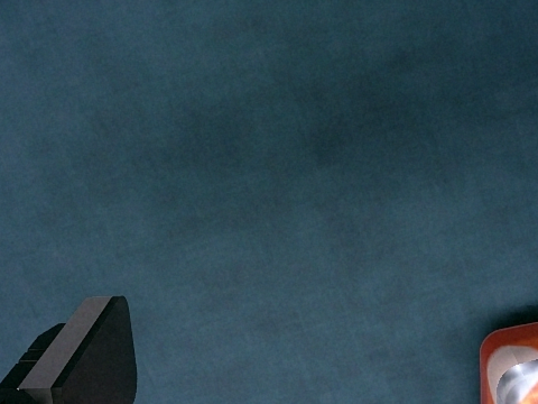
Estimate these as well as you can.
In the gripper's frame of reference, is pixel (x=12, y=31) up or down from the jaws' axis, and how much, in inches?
up by 2.0
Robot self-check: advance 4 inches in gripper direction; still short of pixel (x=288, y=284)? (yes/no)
No.
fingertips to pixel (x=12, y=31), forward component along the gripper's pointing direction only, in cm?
6.1
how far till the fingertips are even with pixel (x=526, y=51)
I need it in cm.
6.0
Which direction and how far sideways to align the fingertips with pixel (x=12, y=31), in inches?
left by 3.4
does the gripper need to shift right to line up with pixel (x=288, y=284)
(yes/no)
No.
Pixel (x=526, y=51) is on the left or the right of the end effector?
right
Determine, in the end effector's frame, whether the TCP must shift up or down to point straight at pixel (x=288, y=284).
down
